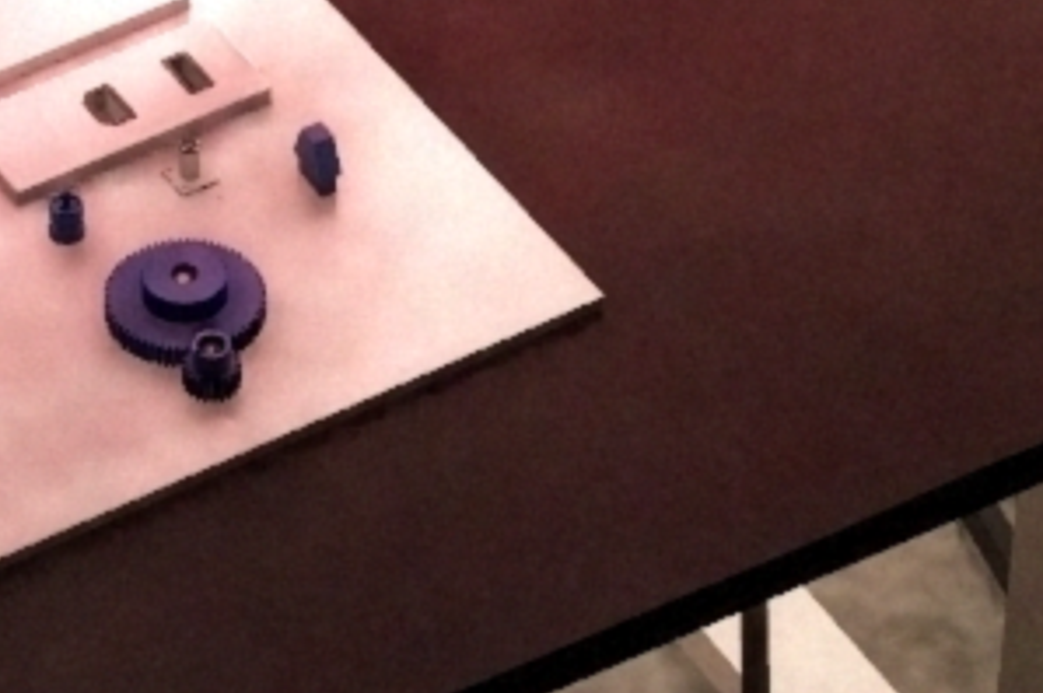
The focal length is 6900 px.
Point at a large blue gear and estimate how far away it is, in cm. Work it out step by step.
Location: (134, 313)
Edges: (105, 302), (266, 302)
Apparent size = 266 − 105 = 161 px
Actual size ≈ 6.1 cm
Depth = focal length × actual size / apparent size = 6900 × 6.1 / 161 = 261.4 cm
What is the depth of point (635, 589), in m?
2.545
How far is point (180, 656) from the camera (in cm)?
252.8
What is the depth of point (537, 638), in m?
2.528
